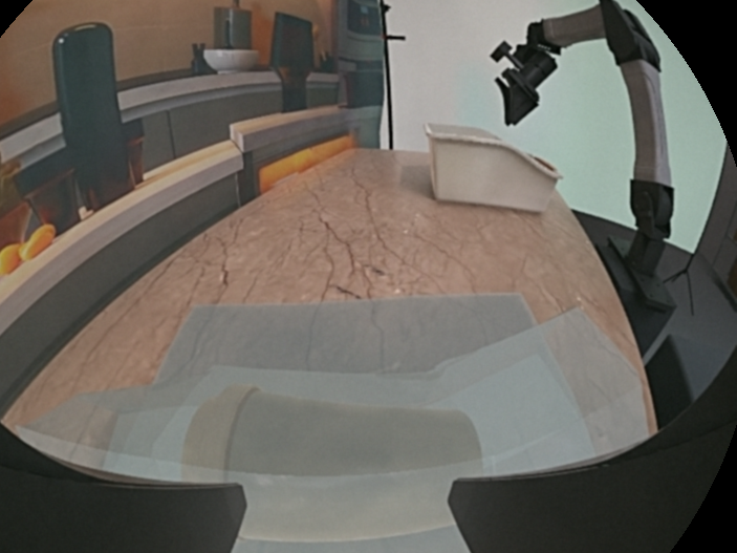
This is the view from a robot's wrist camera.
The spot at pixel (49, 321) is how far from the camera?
around 10.3 inches

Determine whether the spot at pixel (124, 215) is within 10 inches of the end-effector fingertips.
no

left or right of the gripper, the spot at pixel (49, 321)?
left

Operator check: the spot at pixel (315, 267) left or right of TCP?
left

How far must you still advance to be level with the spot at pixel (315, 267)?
around 12.0 inches

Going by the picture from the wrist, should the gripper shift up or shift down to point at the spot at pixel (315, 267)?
up

